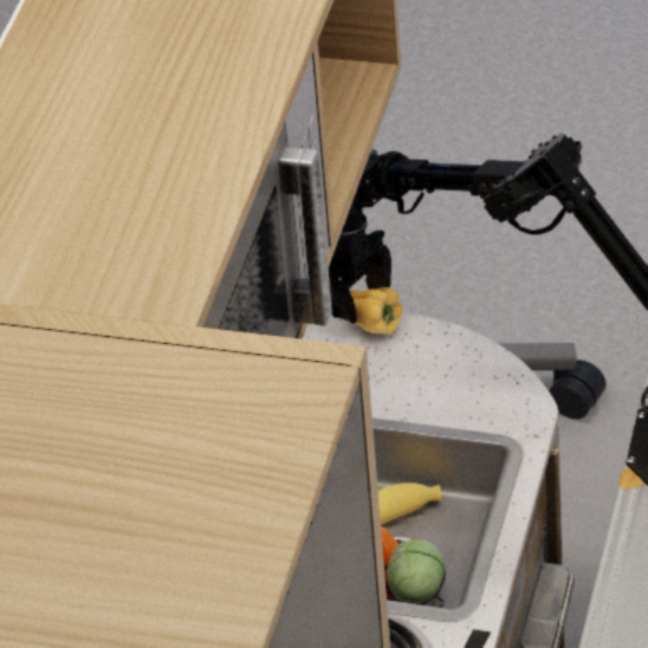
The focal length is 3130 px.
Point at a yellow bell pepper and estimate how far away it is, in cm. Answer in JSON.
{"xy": [383, 311], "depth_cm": 330.0}
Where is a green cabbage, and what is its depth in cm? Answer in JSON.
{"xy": [407, 583], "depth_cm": 304.4}
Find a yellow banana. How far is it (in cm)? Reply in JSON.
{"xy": [412, 500], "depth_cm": 319.0}
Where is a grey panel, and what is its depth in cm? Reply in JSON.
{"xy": [344, 586], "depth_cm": 230.8}
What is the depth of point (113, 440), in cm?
224.1
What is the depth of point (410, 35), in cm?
464.8
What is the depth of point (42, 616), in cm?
211.6
